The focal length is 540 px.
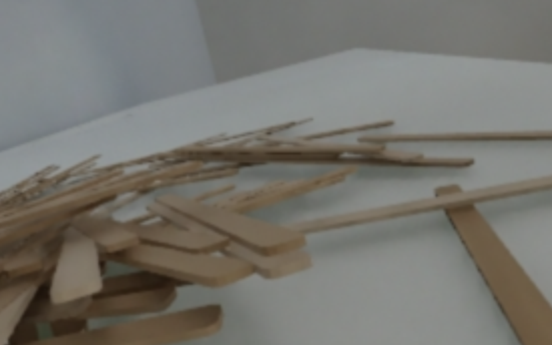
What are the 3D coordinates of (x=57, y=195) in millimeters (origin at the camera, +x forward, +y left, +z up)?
(120, 50, -5)

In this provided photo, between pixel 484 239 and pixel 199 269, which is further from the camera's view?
pixel 484 239

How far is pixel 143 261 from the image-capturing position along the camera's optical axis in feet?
0.233

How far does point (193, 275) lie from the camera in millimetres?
58

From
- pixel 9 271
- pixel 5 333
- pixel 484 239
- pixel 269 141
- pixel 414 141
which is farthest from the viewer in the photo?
pixel 269 141

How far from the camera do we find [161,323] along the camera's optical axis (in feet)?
0.207

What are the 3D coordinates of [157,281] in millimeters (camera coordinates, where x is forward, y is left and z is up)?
(75, 17, -15)

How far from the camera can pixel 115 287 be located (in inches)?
3.02

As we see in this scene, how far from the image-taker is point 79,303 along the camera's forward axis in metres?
0.074

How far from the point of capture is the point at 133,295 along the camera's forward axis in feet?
0.245

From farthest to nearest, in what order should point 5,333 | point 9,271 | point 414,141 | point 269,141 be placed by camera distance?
point 269,141 → point 414,141 → point 9,271 → point 5,333

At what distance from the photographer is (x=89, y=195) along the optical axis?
92 millimetres

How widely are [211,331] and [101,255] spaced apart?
0.035m

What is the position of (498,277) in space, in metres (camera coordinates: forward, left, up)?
(0.081, -0.031, -0.015)

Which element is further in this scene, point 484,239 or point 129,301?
point 484,239

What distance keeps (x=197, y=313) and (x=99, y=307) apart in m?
0.019

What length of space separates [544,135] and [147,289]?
120mm

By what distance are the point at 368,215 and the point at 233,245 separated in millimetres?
48

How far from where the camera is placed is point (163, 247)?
7.8 cm

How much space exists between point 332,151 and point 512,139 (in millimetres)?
49

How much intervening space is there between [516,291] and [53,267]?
6.7 centimetres

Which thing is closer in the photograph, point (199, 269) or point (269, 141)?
point (199, 269)

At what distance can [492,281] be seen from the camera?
0.263 ft
